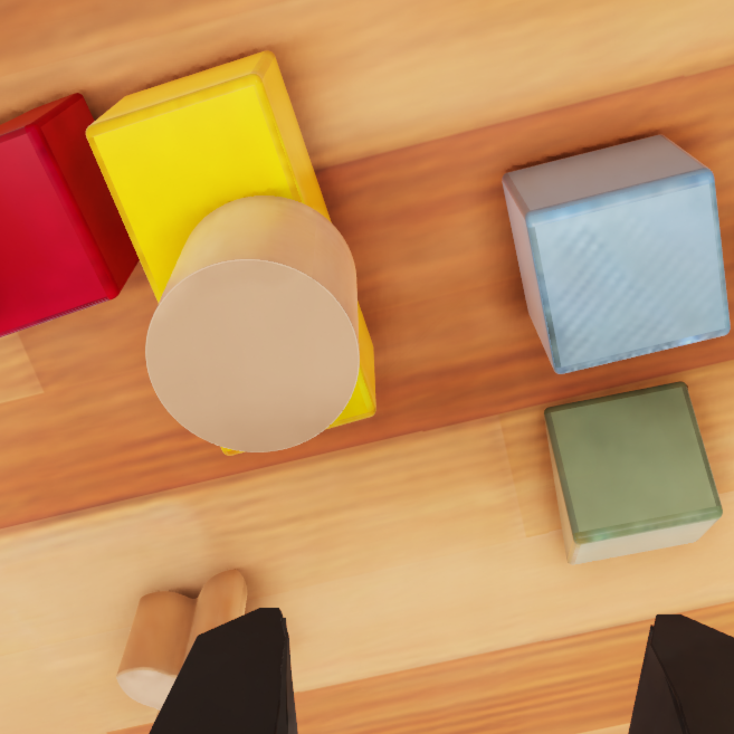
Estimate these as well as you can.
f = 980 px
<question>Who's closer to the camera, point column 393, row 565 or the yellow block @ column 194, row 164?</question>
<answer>the yellow block @ column 194, row 164</answer>
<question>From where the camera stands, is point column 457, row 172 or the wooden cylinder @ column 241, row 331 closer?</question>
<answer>the wooden cylinder @ column 241, row 331</answer>
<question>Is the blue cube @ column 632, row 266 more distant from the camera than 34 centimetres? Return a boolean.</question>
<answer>false</answer>
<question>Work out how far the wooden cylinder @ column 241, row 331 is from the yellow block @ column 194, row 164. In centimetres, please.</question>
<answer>about 3.5 centimetres</answer>
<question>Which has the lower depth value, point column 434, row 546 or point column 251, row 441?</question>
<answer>point column 251, row 441</answer>
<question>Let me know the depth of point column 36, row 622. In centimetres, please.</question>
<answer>about 22.4 centimetres</answer>
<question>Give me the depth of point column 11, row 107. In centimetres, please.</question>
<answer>about 17.5 centimetres</answer>
